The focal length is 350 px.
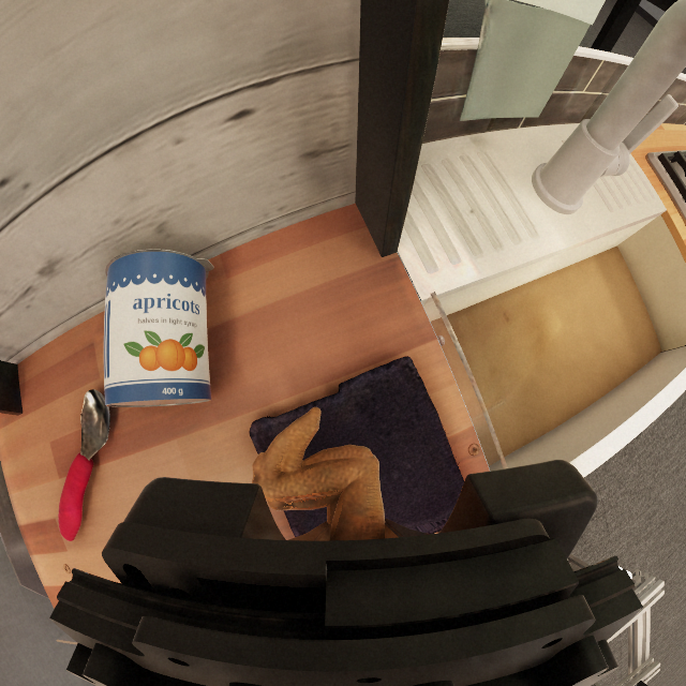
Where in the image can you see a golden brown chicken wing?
(333, 483)

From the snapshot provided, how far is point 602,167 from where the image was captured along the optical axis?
17.2 centimetres

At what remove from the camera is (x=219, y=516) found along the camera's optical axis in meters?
0.041

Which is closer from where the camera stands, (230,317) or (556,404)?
(230,317)

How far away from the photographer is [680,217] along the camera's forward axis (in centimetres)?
23.2

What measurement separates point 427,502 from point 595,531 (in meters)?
0.863

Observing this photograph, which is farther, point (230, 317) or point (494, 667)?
point (230, 317)

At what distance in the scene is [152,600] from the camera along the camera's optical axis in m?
0.032

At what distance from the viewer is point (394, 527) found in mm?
113

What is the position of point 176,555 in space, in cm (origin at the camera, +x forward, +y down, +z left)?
(3.3, 2.5, 2.0)

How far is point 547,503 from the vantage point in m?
0.039

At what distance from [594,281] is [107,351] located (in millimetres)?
449

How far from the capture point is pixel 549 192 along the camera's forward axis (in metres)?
0.221

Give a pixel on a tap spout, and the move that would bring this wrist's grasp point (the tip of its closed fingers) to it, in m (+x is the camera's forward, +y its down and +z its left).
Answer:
(609,119), offset (-0.005, -0.225, -0.162)

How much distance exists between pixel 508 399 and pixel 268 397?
0.736 ft

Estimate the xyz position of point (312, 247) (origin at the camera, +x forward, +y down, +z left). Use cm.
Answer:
(22.2, -6.3, 2.0)

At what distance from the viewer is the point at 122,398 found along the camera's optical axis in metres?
0.142

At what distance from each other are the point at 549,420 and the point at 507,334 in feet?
0.315

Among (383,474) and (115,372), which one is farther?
(383,474)

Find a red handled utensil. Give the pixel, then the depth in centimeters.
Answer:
[68,524], 17.2 centimeters
